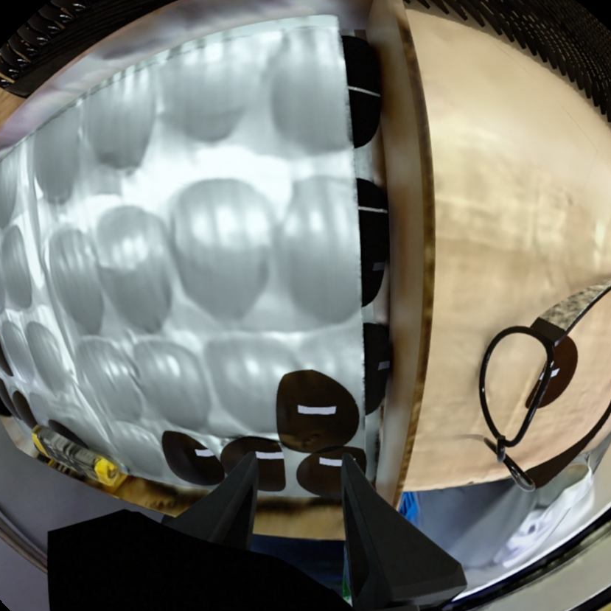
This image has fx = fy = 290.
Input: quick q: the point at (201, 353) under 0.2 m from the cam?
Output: Yes
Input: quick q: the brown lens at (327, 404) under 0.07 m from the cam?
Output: No
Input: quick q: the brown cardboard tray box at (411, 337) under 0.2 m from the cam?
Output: Yes
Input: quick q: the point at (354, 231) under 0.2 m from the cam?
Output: Yes
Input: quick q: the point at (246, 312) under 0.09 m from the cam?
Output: No
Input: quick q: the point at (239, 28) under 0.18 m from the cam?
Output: Yes
